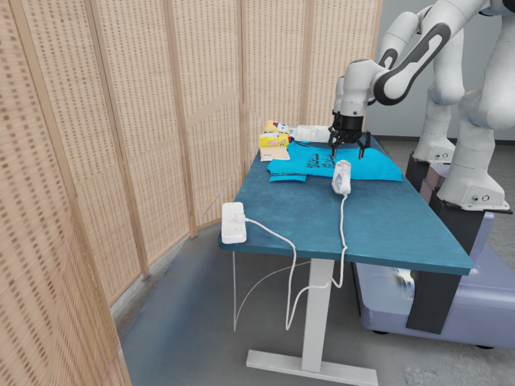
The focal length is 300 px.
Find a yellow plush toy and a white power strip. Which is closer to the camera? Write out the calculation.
Yellow plush toy: pixel (271, 127), depth: about 186.5 cm
White power strip: pixel (236, 234), depth: about 85.8 cm
Depths: 85.8 < 186.5
Answer: white power strip
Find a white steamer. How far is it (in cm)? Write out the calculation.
Location: (343, 172)
Endpoints: (340, 194), (341, 163)
Size in pixels = sqrt((341 - 340)^2 + (194 - 163)^2) = 31 px
Actual size: about 12.5 cm
Depth = focal length * actual size / size in pixels = 300 * 12.5 / 31 = 121.0 cm
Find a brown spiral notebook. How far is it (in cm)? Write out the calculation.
Location: (271, 153)
Endpoints: (259, 154), (288, 153)
Size in pixels = sqrt((288 - 259)^2 + (154 - 153)^2) = 29 px
Actual size: about 15.3 cm
Depth = focal length * actual size / size in pixels = 300 * 15.3 / 29 = 158.3 cm
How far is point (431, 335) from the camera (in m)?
1.356
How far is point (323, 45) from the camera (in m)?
2.146
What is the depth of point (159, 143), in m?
1.810
